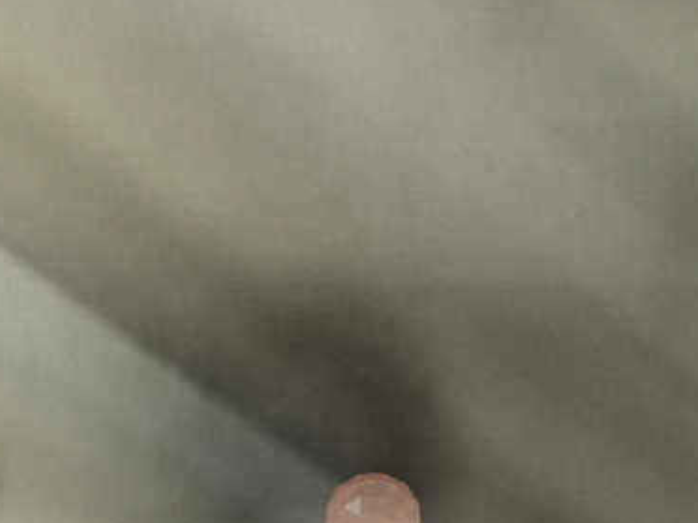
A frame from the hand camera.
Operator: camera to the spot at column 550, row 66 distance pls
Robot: 0.115m
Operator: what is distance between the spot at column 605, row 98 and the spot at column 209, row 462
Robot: 0.061m
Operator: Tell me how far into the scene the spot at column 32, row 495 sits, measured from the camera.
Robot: 0.133m
